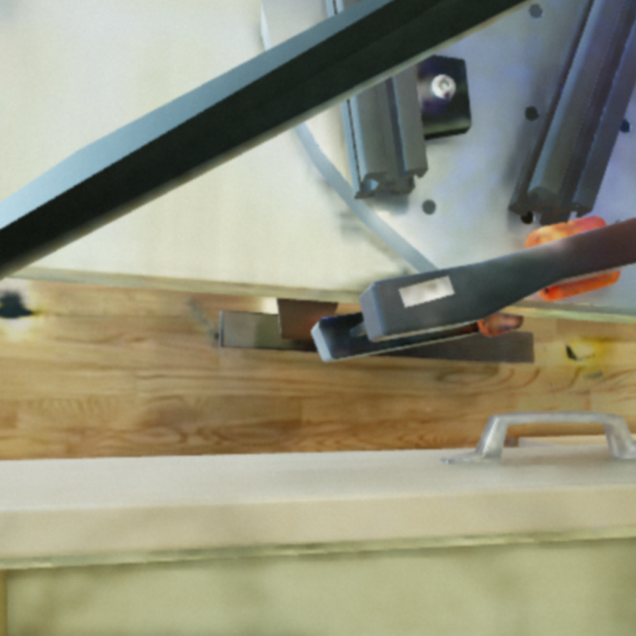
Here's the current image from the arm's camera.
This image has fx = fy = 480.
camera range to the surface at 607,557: 27.9 cm
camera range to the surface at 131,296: 103.2 cm
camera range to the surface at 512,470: 22.5 cm
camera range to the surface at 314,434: 102.7 cm
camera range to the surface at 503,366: 109.9 cm
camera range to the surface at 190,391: 101.3 cm
